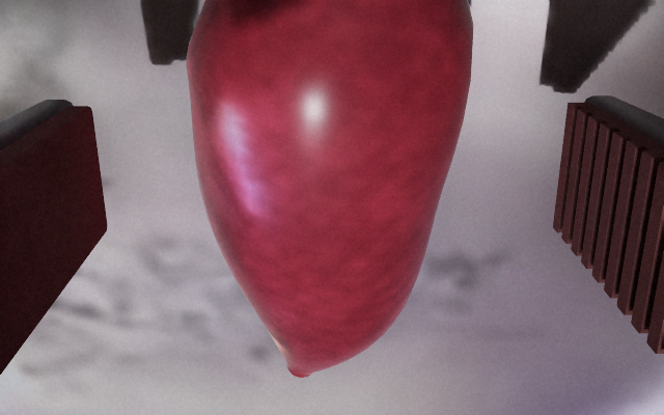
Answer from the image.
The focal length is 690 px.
(1) Tell me the distance from the viewpoint to the red sweet potato at (x=306, y=233).
Solution: It's roughly 0.102 m from the lens.
(2) Let me know the depth of the point at (x=292, y=64).
Solution: The camera is 0.088 m from the point at (x=292, y=64).
(3) From the camera, how far is the point at (x=83, y=413)?
Solution: Approximately 0.190 m.
(4) Check whether the distance from the camera to the point at (x=44, y=97) exceeds 0.33 m.
Solution: no
(5) Estimate the distance from the camera to the point at (x=232, y=185).
Solution: The point at (x=232, y=185) sits about 0.101 m away.
(6) How far does the point at (x=153, y=245) lie from the point of view of this shot?
Solution: Its depth is about 0.159 m.
(7) Guess how far the point at (x=201, y=261) is from the lens.
Solution: It's 0.161 m away.
